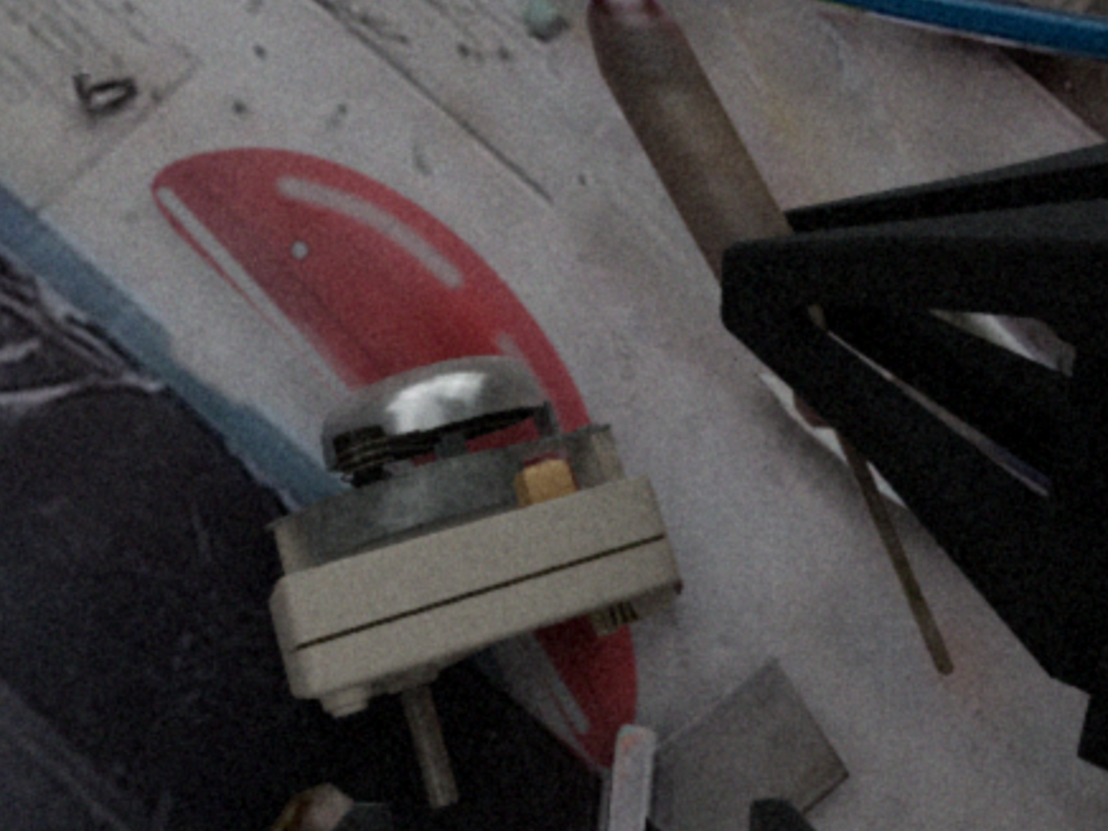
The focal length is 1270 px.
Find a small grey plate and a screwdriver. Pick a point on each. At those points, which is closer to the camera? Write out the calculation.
Small grey plate: at (705, 819), depth: about 26.0 cm
Screwdriver: at (695, 120), depth: about 20.6 cm
Comparison: 20.6 < 26.0
Closer to the camera: screwdriver
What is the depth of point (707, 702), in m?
0.269
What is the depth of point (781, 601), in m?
0.279
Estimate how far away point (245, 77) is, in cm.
28.2
